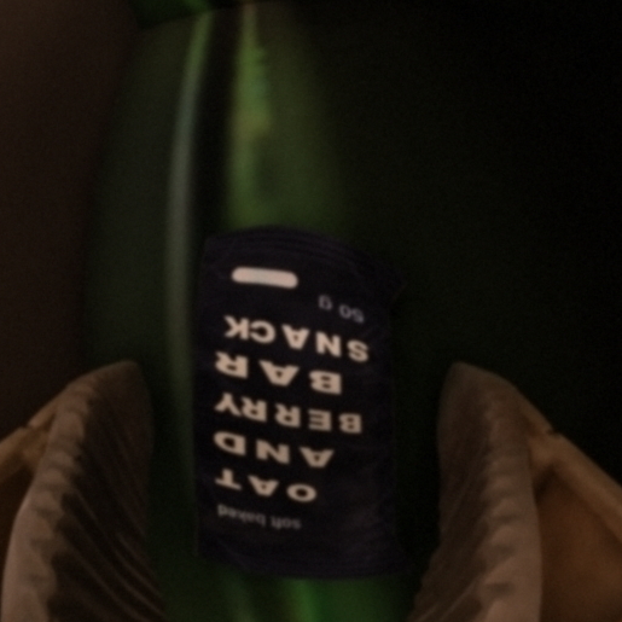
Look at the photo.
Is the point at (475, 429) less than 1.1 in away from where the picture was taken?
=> no
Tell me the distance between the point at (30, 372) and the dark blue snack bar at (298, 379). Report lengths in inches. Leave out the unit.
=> 3.3
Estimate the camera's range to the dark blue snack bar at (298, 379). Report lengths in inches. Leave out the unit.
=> 3.5
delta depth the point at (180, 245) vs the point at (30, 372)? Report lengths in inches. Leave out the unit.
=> 1.5
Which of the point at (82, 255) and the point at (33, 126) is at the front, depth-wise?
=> point at (33, 126)
